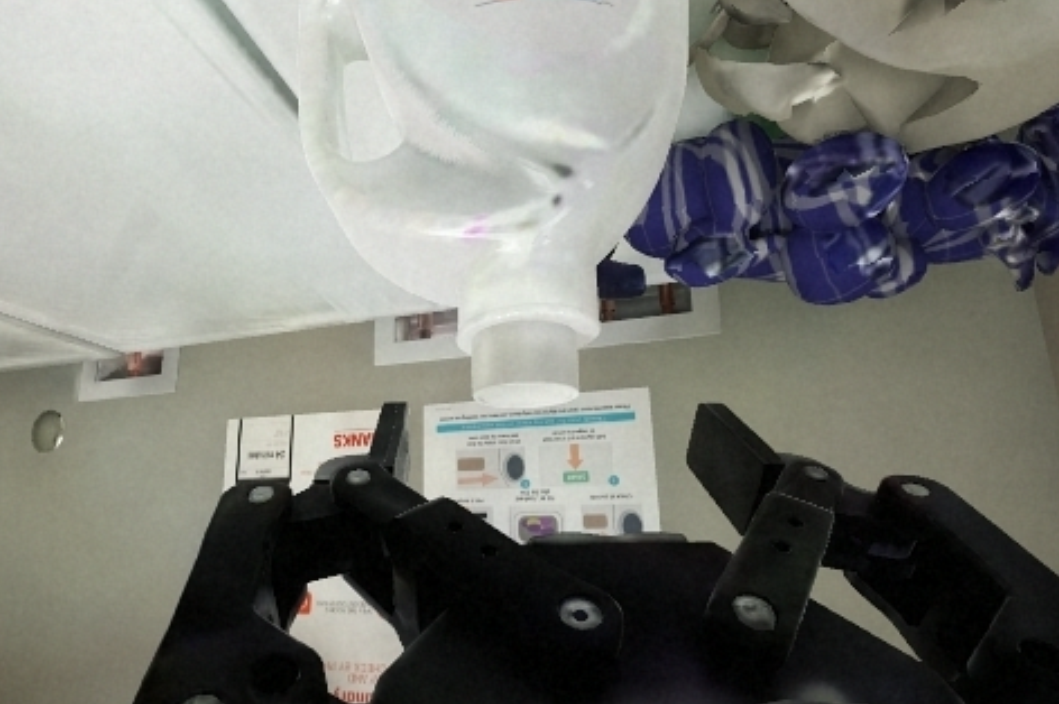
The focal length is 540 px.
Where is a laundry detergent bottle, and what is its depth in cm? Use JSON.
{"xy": [526, 23], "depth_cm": 20.9}
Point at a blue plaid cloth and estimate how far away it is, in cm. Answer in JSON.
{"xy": [914, 218], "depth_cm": 43.9}
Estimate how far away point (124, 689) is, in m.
1.085
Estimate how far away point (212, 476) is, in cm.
111.9
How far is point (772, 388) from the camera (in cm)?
86.6
